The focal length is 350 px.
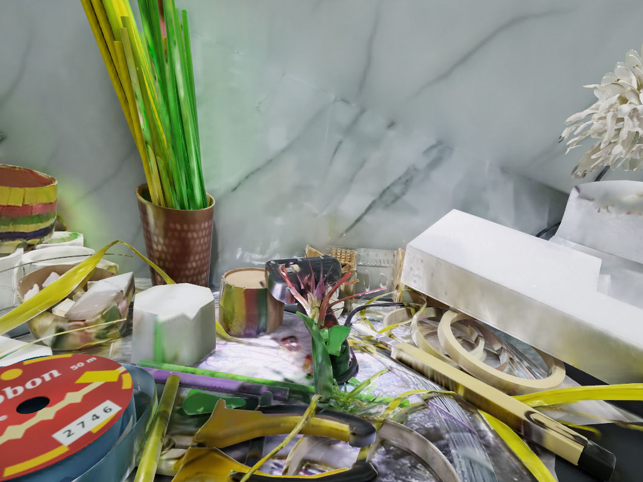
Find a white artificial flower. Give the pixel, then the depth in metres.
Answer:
(622,98), 0.266 metres

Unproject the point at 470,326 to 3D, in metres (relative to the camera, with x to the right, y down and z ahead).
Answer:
(0.140, 0.080, 0.322)

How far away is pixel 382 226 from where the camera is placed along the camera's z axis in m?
0.40

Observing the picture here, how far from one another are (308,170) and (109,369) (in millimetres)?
260

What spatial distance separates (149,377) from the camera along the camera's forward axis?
21.2cm

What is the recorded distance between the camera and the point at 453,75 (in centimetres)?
36.1

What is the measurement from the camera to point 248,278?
31.7 centimetres

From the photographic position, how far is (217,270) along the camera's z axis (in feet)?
1.34

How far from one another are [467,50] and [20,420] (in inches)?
17.32

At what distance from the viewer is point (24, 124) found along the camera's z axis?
36.7 cm

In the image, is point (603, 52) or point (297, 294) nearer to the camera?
point (297, 294)

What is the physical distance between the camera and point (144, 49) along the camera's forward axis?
0.35m

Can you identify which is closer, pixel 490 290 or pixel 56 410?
pixel 56 410

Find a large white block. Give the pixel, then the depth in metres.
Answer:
(464,264), 0.289 metres

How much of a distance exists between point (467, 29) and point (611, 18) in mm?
152

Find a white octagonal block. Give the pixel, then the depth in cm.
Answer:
[159,325], 23.9 cm

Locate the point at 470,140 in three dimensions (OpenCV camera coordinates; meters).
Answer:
(0.164, -0.110, 0.377)

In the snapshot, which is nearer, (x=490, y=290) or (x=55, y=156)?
(x=490, y=290)

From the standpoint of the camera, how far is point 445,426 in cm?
20.7

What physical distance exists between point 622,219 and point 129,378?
0.39 meters
